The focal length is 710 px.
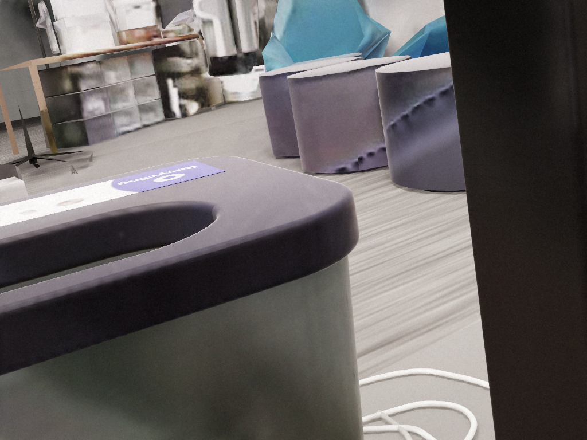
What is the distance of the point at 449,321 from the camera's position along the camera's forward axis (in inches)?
56.22

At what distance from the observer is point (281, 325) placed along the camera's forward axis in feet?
1.207

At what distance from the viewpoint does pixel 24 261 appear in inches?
17.13

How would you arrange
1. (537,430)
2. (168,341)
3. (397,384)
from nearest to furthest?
(537,430)
(168,341)
(397,384)

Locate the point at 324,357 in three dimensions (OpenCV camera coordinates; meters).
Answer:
(0.017, 0.075, 0.386)

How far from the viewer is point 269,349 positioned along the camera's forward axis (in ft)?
1.209

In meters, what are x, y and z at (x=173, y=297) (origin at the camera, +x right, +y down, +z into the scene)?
(-0.056, 0.036, 0.331)

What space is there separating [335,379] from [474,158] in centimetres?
18.9

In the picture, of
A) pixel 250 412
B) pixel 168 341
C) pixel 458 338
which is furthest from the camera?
pixel 458 338

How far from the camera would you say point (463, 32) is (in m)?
0.234

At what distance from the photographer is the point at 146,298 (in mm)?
325

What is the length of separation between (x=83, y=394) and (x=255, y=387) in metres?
0.088

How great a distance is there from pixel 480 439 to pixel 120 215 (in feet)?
2.519

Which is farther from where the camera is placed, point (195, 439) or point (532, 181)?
point (195, 439)

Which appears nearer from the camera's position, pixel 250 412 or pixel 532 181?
pixel 532 181

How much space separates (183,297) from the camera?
1.092ft

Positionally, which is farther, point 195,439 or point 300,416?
point 300,416

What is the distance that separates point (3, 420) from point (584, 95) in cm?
27.3

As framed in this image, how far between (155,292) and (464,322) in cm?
117.1

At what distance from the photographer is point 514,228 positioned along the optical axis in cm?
24.0

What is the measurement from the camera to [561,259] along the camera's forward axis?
0.744 ft

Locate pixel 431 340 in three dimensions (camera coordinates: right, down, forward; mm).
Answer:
(267, 232, 1362)

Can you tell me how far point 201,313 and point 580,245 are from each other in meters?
0.189
